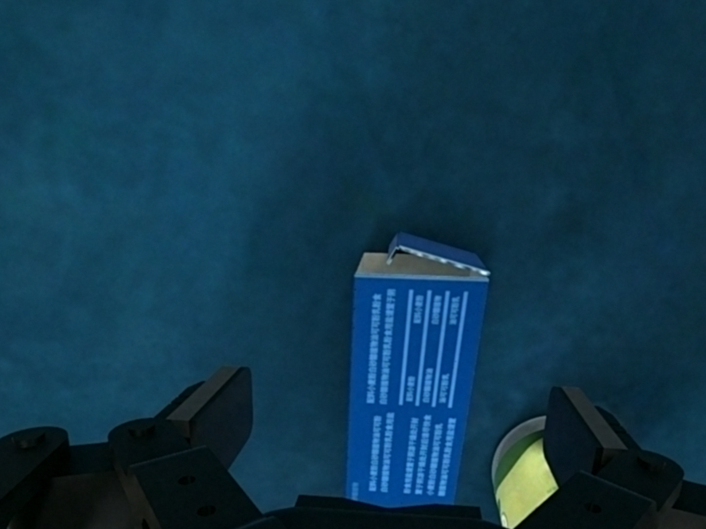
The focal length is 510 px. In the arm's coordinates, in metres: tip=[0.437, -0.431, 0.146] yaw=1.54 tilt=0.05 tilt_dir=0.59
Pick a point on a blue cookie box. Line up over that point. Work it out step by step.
Blue cookie box: at (402, 363)
Spot straight below the gripper: (400, 339)
Gap right in the image ≈ 0.001 m
Gap up in the image ≈ -0.010 m
Image right, in the arm's axes = (cos(yaw), sin(yaw)) = (cos(1.54), sin(1.54)) = (0.031, 1.000)
Image up, in the arm's axes = (-sin(yaw), cos(yaw)) = (-1.000, 0.031)
Move = gap right × image right + gap up × image up = 0.001 × (0.031, 1.000) + (-0.010) × (-1.000, 0.031) = (0.010, 0.001) m
New position = tip + move = (0.437, -0.431) + (0.010, 0.001) = (0.447, -0.430) m
Length of the move = √(0.010² + 0.001²) = 0.010 m
Already lined up (within 0.02 m)? 0.010 < 0.02, so yes
